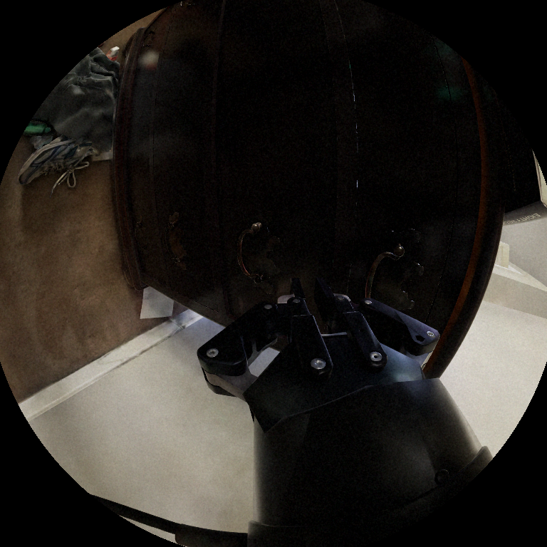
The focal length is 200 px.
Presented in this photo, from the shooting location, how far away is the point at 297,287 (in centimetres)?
15.0

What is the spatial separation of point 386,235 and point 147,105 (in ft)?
1.589

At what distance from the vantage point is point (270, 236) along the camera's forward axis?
20.9 centimetres

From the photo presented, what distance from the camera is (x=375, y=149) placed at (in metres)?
0.121

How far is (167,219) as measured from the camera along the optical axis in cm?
30.1

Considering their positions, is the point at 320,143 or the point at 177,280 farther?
the point at 177,280

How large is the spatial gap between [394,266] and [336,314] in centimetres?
7.9

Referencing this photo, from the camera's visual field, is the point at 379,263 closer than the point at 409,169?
No

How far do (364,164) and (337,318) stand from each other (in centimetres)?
12.1

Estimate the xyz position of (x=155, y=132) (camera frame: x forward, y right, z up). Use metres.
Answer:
(0.247, -0.212, 0.253)

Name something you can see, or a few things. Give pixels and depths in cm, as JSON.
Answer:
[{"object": "sneaker", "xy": [89, 144], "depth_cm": 27.0}, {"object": "dresser drawer", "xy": [182, 107], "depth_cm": 19.9}]

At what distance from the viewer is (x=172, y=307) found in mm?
731

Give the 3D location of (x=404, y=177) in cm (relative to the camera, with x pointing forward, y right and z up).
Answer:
(11.7, 10.2, 7.4)

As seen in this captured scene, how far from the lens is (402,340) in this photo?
0.337 ft

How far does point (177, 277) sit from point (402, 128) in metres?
0.389

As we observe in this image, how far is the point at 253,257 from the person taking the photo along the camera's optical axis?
233mm

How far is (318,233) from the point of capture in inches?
7.14

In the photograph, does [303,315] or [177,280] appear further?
[177,280]
